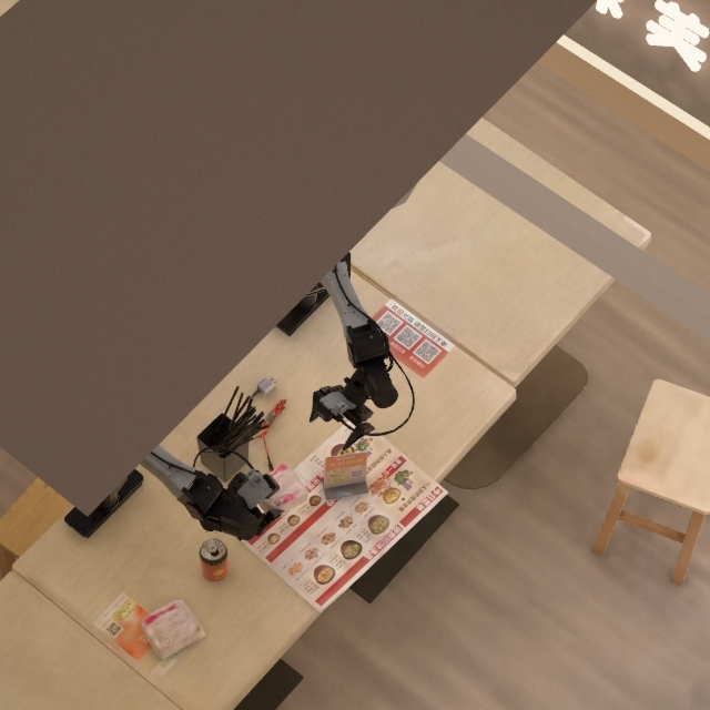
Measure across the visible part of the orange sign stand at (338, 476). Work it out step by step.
Physical size ≈ 10.3 cm
Edge pixels: (321, 479), (366, 472)
Size in the image = √((366 − 321)² + (479 − 472)²) = 46 px
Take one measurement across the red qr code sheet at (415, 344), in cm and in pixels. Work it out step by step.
Physical size ≈ 20.1 cm
Edge pixels: (374, 314), (439, 362)
Size in the image = √((439 − 374)² + (362 − 314)²) = 81 px
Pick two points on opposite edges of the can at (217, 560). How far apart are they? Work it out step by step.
Physical size ≈ 6.3 cm
Edge pixels: (199, 560), (228, 560)
Size in the image = 228 − 199 = 29 px
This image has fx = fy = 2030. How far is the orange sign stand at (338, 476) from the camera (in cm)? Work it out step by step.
Distance from the camera = focal length × physical size / size in the image = 2030 × 10.3 / 46 = 454.5 cm
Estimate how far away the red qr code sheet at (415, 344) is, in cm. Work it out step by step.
Distance from the camera = focal length × physical size / size in the image = 2030 × 20.1 / 81 = 503.7 cm
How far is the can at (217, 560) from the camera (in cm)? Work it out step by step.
Distance from the camera = focal length × physical size / size in the image = 2030 × 6.3 / 29 = 441.0 cm
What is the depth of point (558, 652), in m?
5.304
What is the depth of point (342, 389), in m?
4.483
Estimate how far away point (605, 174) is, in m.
6.061
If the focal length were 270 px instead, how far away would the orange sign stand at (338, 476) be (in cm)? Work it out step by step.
Distance from the camera = focal length × physical size / size in the image = 270 × 10.3 / 46 = 60.5 cm
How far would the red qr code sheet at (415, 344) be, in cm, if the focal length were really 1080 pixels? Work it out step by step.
Distance from the camera = focal length × physical size / size in the image = 1080 × 20.1 / 81 = 268.0 cm
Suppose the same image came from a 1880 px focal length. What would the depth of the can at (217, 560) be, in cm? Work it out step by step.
Distance from the camera = focal length × physical size / size in the image = 1880 × 6.3 / 29 = 408.4 cm
